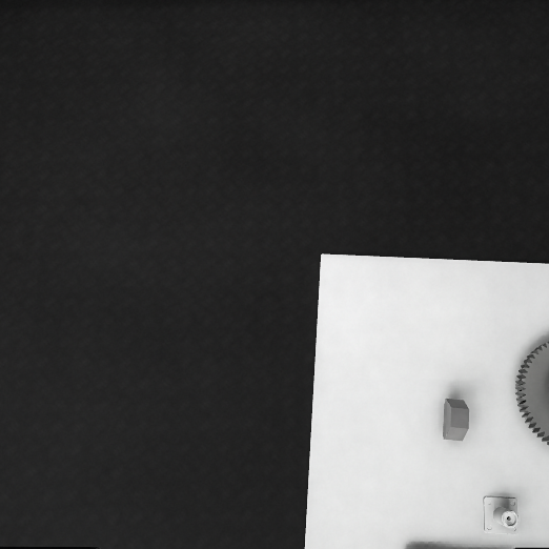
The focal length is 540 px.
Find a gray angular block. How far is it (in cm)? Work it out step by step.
Position in the image: (450, 425)
Opposite edges: (455, 399), (455, 440)
Apparent size = 440 − 399 = 41 px
Actual size ≈ 2.1 cm
Depth = focal length × actual size ÷ apparent size = 540 × 2.1 ÷ 41 = 27.7 cm
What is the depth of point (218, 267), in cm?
32.5
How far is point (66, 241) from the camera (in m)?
0.33
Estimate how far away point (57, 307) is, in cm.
32.0
